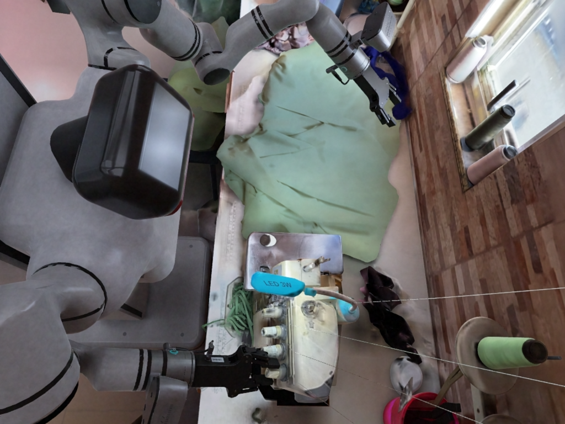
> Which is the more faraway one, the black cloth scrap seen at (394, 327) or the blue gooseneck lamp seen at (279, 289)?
That would be the black cloth scrap.
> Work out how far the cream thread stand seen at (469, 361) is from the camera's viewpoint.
The cream thread stand seen at (469, 361) sits about 612 millimetres away.
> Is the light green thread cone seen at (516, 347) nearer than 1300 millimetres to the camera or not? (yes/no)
Yes
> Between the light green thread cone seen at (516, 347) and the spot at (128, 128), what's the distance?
About 586 millimetres.
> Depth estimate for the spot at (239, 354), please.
593 millimetres from the camera.
